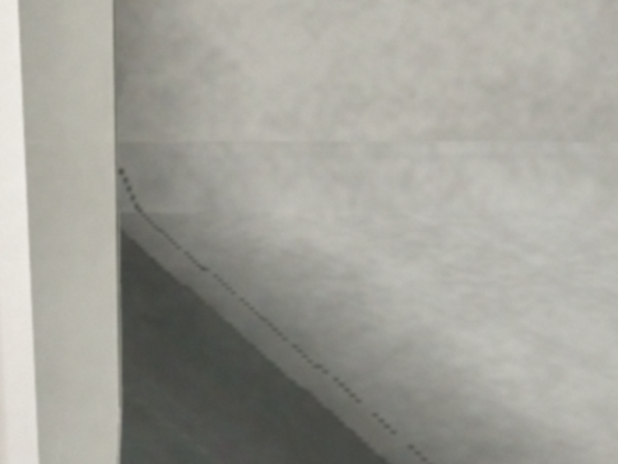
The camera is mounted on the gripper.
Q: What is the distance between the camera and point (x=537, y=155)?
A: about 48.7 cm
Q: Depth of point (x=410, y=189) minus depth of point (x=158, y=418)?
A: about 10.8 cm
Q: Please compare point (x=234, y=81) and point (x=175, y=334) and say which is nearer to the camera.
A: point (x=175, y=334)
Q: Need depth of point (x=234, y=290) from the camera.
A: about 42.7 cm
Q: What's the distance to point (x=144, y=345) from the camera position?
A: about 39.9 cm
